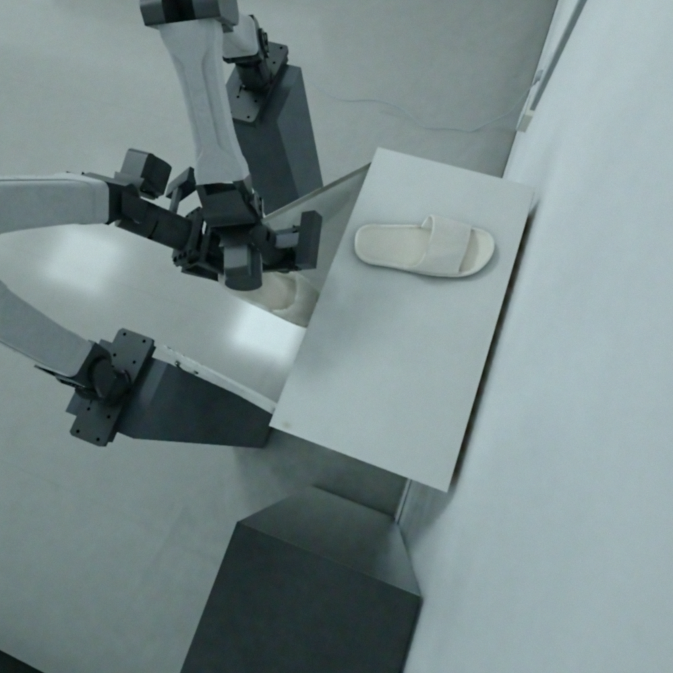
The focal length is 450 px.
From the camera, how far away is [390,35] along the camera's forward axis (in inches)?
82.22

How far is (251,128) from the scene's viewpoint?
0.962 meters

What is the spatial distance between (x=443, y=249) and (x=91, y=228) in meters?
1.742

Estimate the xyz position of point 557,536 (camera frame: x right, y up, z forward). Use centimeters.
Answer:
(16.4, -14.9, 33.3)

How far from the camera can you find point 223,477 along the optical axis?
1.629 metres

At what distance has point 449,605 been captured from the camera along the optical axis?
1.816 feet

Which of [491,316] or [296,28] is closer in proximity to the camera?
[491,316]

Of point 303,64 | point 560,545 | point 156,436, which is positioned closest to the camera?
point 560,545

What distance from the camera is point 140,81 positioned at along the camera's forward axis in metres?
2.141

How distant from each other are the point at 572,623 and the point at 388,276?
63.1cm

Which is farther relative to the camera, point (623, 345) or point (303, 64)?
point (303, 64)

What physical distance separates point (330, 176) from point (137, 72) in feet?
3.704

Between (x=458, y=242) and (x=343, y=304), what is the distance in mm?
232

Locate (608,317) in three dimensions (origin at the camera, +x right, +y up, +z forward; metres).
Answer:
(0.227, 0.016, 0.374)

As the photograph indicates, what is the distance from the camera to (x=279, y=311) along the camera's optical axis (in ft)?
2.787

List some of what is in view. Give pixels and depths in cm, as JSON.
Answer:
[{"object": "white slipper", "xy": [465, 257], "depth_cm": 82.1}]

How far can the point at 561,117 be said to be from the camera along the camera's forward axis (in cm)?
92.6

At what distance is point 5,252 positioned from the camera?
195.5cm
